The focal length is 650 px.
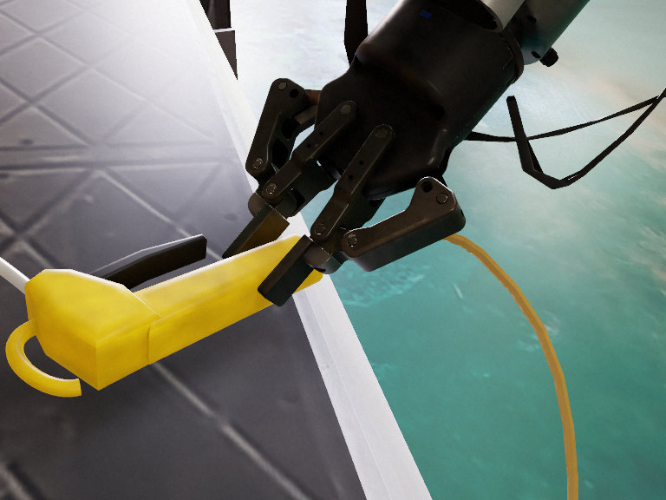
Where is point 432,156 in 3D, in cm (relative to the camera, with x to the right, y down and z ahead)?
(4.9, -4.6, 32.0)

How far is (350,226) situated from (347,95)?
0.236ft

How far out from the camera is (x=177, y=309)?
0.299 m

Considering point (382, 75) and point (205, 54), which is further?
point (205, 54)

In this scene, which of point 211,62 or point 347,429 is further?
point 211,62

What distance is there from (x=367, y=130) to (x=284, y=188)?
5.3 centimetres

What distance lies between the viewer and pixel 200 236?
0.356 m

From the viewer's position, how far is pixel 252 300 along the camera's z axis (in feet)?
1.091

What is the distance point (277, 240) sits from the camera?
35.6 cm

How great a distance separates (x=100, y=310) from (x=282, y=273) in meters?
0.089

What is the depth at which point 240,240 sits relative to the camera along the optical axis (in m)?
0.343

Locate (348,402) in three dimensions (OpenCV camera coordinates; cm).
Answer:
(0.9, 9.1, 38.8)

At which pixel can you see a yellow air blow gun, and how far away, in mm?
[110,341], 276 mm

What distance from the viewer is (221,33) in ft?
5.066

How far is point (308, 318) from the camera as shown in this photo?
1.447 feet

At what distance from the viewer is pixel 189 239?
1.156 ft

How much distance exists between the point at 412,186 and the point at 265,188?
0.253 feet

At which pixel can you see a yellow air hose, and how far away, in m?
[527,312], 0.454 m

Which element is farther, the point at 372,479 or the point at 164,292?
the point at 372,479
